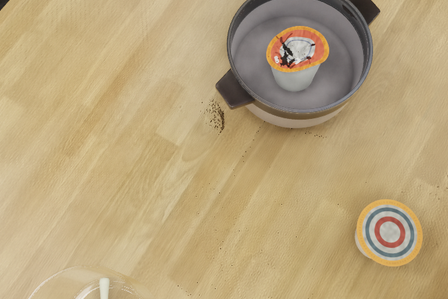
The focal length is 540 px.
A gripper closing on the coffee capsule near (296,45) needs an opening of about 0.050m.
